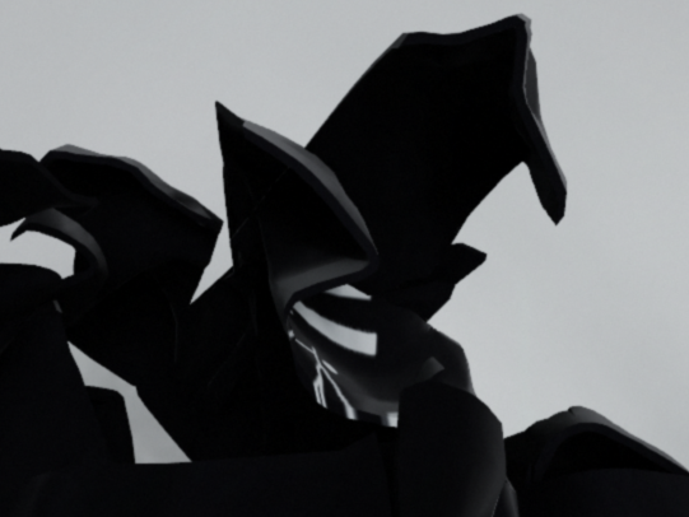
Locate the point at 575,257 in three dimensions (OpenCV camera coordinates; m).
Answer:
(0.108, 0.001, 0.492)

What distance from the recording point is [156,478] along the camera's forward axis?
0.103 meters

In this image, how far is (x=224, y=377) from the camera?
0.977 feet

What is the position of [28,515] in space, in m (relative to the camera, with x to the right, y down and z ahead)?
(-0.031, 0.025, 0.095)

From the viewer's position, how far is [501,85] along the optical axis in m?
0.237

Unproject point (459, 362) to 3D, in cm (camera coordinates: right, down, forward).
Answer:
(2.8, 2.6, 25.3)

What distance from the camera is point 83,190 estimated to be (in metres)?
0.284

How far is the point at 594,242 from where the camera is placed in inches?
19.46

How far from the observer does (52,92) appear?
0.500 m

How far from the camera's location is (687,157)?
50.7cm

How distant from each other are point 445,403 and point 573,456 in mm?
121

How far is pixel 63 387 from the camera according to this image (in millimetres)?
244

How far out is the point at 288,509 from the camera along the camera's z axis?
0.360 ft
